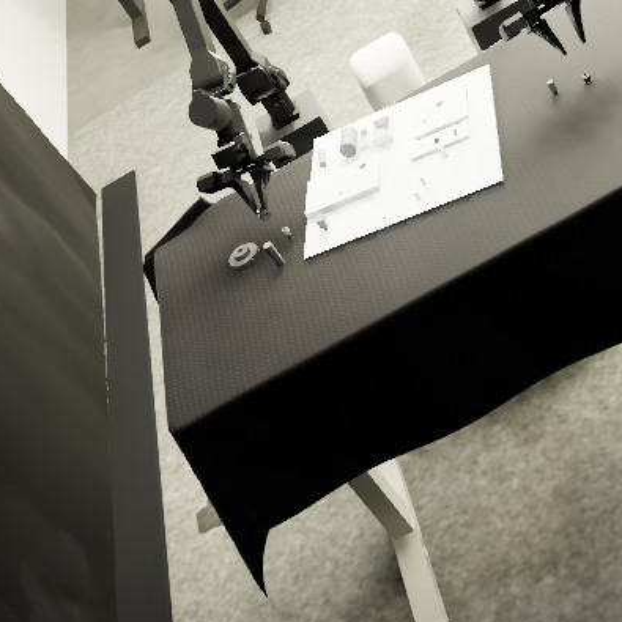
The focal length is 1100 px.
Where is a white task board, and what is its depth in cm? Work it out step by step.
Position in the image: (389, 181)
Edges: (307, 199), (495, 123)
Apparent span = √((495 - 307)² + (199 - 123)²) = 203 px
Real span ≈ 37.8 cm
Depth = focal length · real span / apparent span = 1100 · 37.8 / 203 = 204.8 cm
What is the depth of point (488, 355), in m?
1.842
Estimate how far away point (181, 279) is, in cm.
211.6
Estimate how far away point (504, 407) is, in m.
2.644
